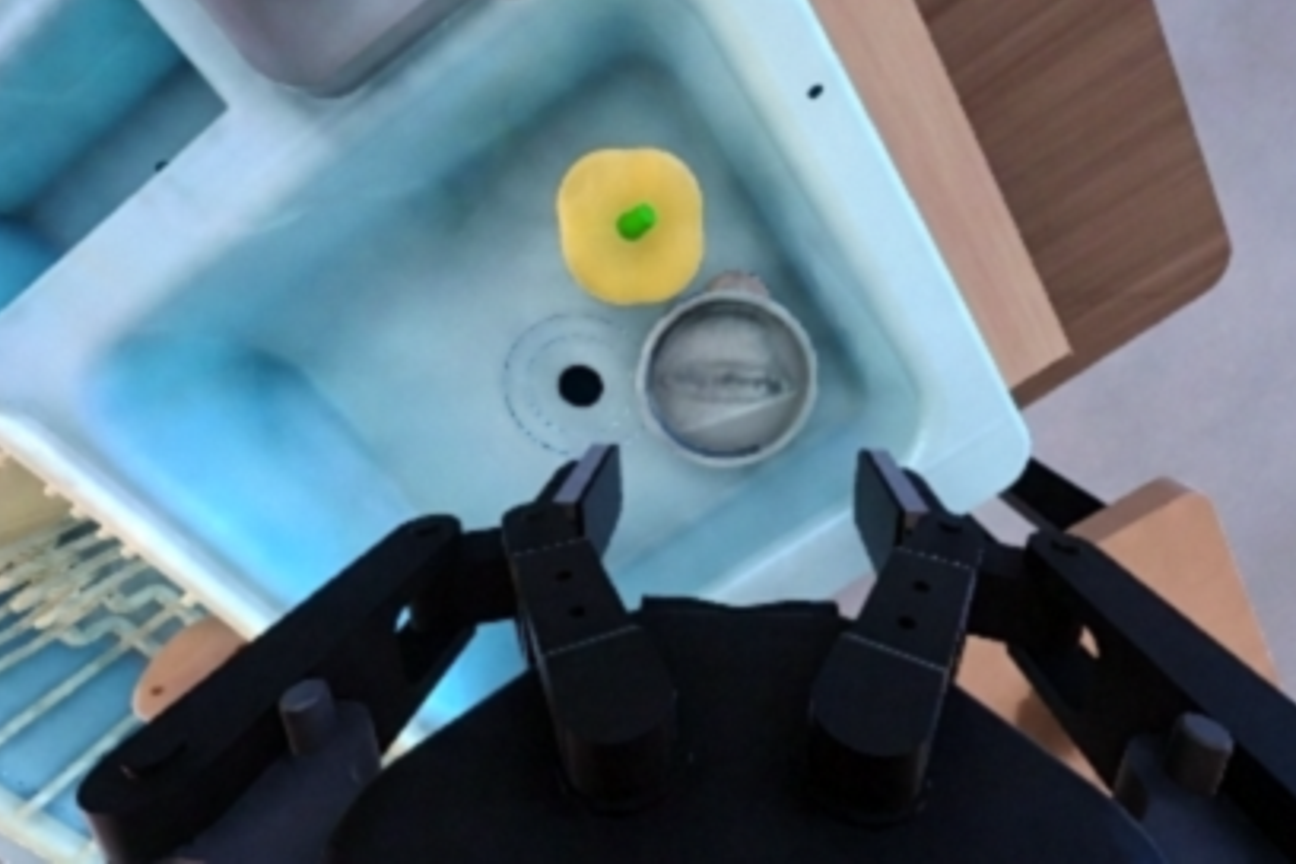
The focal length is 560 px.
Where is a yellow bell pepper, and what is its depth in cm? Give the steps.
Position in the image: (630, 236)
Endpoints: (630, 150), (630, 304)
Apparent size = 304 − 150 = 154 px
True size ≈ 4.2 cm
Depth = focal length × true size / apparent size = 560 × 4.2 / 154 = 15.3 cm
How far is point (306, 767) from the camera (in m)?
0.07
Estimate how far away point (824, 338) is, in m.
0.22
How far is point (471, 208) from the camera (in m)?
0.20
